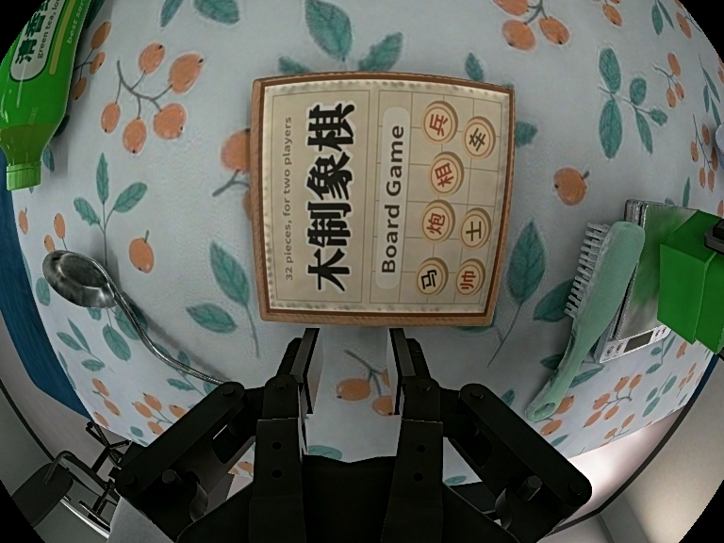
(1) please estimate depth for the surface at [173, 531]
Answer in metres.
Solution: Approximately 0.041 m.
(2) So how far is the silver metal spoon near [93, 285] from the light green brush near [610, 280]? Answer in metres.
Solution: Around 0.329 m.
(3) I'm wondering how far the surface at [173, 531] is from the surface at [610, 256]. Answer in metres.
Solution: They're about 0.211 m apart.
